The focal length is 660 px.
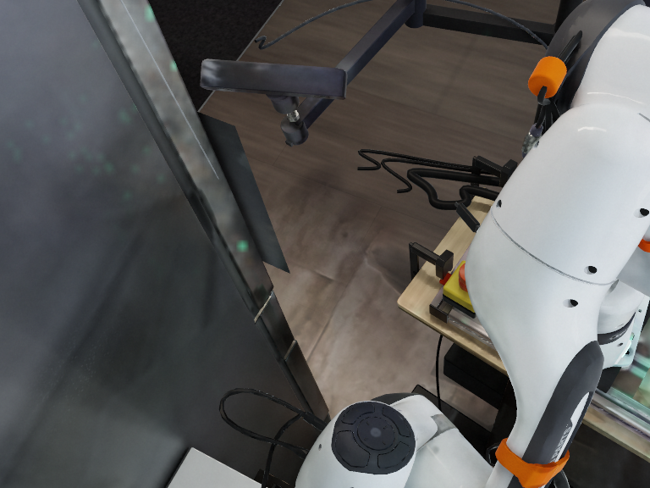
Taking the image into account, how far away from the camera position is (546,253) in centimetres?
46.0

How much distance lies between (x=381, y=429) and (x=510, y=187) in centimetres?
22.3

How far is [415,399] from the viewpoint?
24.85 inches

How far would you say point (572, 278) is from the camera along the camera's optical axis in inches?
18.23

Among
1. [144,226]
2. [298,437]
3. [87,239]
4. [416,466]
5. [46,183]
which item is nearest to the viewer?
[416,466]

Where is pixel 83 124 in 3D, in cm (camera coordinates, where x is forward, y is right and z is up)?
(64.5, -23.2, 11.5)

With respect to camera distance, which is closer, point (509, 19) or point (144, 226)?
point (144, 226)

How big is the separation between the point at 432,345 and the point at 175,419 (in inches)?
45.45

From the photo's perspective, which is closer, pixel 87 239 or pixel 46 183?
pixel 46 183

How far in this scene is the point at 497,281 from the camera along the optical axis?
490 millimetres

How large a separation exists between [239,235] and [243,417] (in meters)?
0.465

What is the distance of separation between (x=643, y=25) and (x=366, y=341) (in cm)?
167.3

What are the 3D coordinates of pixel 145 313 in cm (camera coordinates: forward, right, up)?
(86.0, -23.2, -8.9)

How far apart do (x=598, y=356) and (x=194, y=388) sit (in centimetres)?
72.8

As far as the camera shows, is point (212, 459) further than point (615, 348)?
Yes

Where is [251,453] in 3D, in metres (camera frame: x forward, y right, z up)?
(1.441, -0.159, -0.457)

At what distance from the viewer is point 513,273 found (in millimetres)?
478

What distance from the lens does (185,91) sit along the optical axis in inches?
30.30

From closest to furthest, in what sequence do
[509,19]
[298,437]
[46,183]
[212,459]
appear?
[46,183] < [509,19] < [212,459] < [298,437]

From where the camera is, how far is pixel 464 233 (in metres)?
1.273

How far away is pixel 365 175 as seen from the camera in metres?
2.404

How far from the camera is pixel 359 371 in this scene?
2.040m

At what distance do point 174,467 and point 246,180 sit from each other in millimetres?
521
